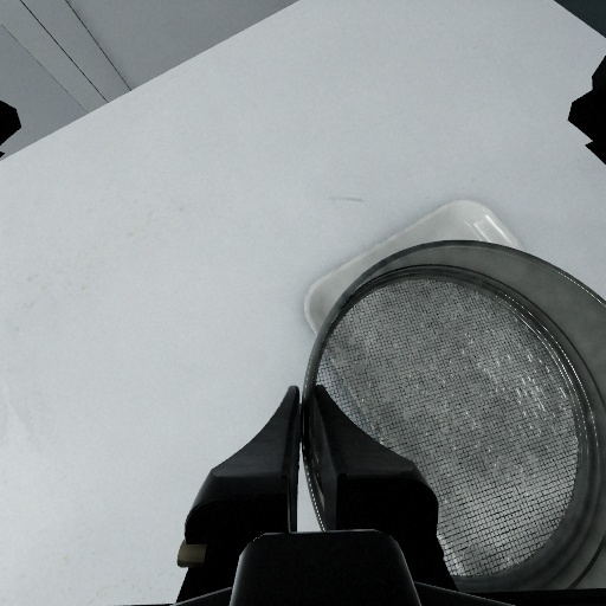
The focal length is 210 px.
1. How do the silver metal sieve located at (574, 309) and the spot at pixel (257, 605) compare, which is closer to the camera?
The spot at pixel (257, 605)
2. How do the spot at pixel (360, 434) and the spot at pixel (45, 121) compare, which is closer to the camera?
The spot at pixel (360, 434)
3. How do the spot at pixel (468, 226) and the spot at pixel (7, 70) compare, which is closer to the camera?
The spot at pixel (468, 226)
